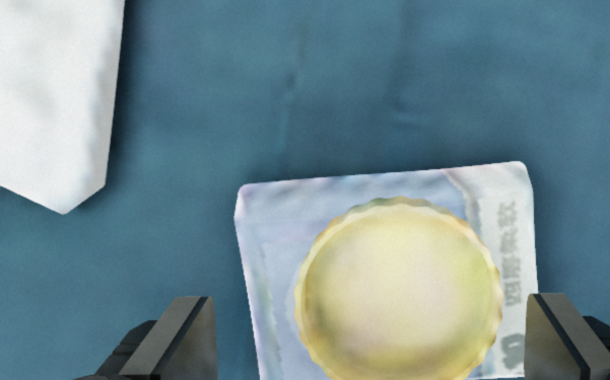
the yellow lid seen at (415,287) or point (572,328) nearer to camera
Between the yellow lid seen at (415,287) and point (572,328), the lens is nearest to point (572,328).
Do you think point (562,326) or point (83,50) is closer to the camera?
Of point (562,326) and point (83,50), the one in front from the camera's view is point (562,326).
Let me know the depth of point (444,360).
The camera sees point (444,360) at a depth of 17.4 cm.
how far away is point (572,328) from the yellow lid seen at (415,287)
A straight line from the yellow lid seen at (415,287) to point (572,328) would be 5.1 cm long.
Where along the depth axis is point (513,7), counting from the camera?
From where the picture was taken, point (513,7) is about 17.9 cm away.
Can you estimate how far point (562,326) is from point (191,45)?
Point (562,326) lies at a distance from point (191,45) of about 11.6 cm.
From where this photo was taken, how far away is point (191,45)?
From the lens, point (191,45) is about 18.8 cm away.
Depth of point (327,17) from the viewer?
The z-distance from the camera to point (327,17) is 18.4 cm.
